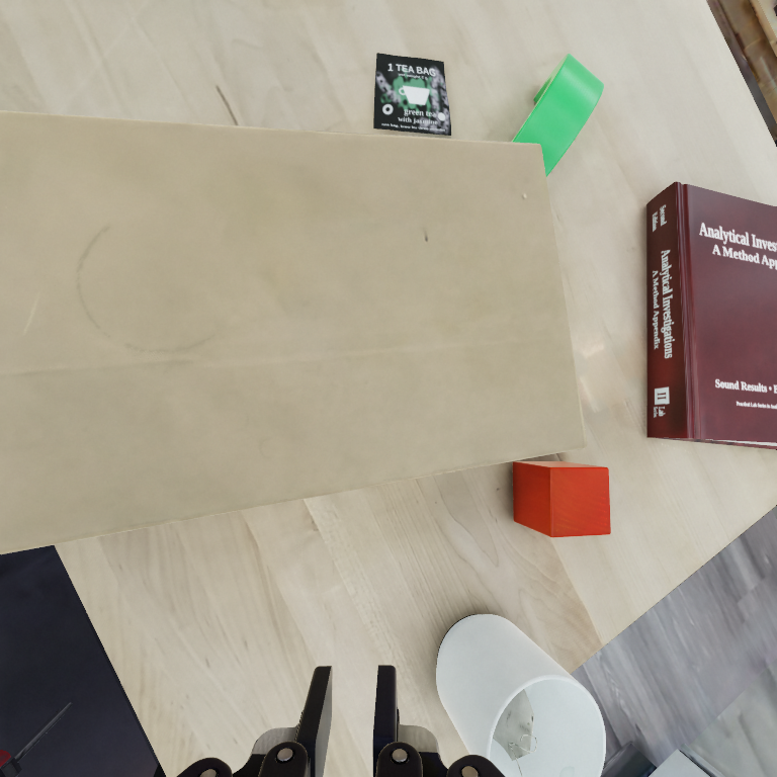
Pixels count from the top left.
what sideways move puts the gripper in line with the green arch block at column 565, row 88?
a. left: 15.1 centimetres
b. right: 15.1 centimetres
b.
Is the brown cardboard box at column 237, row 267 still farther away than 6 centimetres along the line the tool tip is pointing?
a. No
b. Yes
a.
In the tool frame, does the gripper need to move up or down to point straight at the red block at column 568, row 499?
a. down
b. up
b.
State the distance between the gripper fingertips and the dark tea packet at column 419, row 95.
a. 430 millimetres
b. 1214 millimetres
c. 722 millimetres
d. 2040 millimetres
a.
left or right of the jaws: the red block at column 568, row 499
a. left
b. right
b.
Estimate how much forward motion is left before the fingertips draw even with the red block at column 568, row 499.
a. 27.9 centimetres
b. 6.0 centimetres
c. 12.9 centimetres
c.
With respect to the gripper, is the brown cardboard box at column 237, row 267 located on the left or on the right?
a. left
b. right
a.
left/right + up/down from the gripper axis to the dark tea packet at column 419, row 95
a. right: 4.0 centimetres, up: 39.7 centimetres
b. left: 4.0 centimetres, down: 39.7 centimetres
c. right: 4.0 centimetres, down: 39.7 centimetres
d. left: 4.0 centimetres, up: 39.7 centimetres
a.
